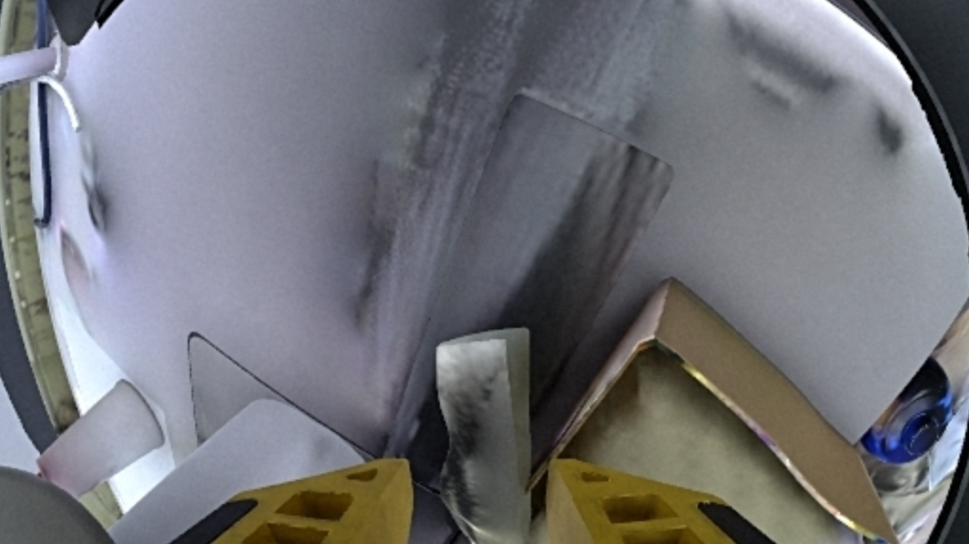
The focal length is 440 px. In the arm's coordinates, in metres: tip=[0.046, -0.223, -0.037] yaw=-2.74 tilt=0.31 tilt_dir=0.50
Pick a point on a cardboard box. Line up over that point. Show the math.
Cardboard box: at (674, 332)
Where the gripper would land: (493, 449)
Error right in the picture: about 0.038 m
Error up in the picture: about 0.027 m
Picture right, in the arm's axes = (cos(yaw), sin(yaw)) = (cos(-2.74), sin(-2.74)) = (-0.920, -0.391)
Picture up, in the arm's axes = (-sin(yaw), cos(yaw)) = (0.391, -0.920)
Move = error right * picture right + error up * picture up = 0.038 * (-0.920, -0.391) + 0.027 * (0.391, -0.920) = (-0.024, -0.040) m
Goal = tip + move = (0.046, -0.223) + (-0.024, -0.040) = (0.022, -0.263) m
Length of the move = sqrt((-0.024)^2 + (-0.040)^2) = 0.047 m
Lined up before moving (within 0.02 m)? 0.047 >= 0.02, so no
